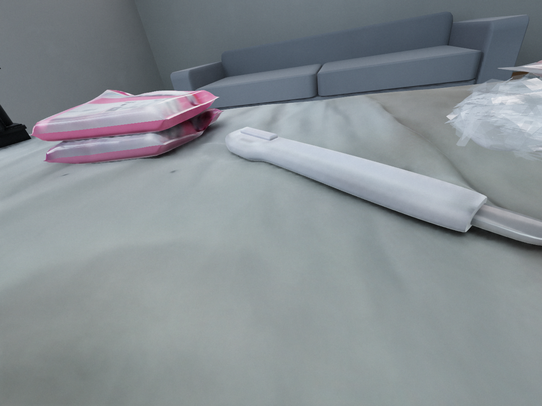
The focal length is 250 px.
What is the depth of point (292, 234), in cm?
8.3
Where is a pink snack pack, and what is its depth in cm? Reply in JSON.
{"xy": [114, 116], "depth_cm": 15.6}
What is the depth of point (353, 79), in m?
1.477
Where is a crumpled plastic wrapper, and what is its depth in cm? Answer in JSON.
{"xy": [517, 122], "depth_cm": 9.8}
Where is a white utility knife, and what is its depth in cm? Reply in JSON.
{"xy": [465, 214], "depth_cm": 6.6}
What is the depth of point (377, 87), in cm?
146.9
